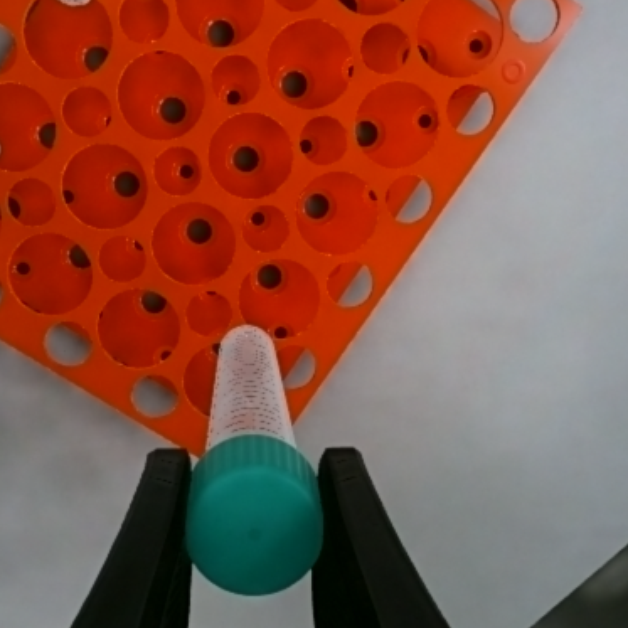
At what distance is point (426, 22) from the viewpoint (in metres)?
0.255

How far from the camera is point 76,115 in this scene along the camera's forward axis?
0.242m

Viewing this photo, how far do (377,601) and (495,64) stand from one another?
0.191m

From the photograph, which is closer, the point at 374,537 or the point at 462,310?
the point at 374,537

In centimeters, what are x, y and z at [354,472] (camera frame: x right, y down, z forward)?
(0.5, 2.3, 9.4)

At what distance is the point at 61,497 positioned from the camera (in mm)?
288

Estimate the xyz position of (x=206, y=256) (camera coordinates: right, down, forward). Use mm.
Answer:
(-46, -25, 263)

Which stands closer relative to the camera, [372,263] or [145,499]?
[145,499]

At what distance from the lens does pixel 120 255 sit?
25.7 cm

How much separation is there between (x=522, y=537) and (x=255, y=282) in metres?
0.184

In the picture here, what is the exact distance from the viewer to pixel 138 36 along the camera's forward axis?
239 millimetres

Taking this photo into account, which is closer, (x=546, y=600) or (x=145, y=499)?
(x=145, y=499)

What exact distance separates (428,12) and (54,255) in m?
0.184

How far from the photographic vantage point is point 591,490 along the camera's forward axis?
0.325 m

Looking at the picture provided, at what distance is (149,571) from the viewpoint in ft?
0.248

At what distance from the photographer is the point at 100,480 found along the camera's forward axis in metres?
0.289

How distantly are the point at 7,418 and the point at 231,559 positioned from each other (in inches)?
8.90

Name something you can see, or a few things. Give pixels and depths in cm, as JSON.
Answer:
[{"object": "orange test tube rack", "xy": [290, 2], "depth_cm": 24.5}]
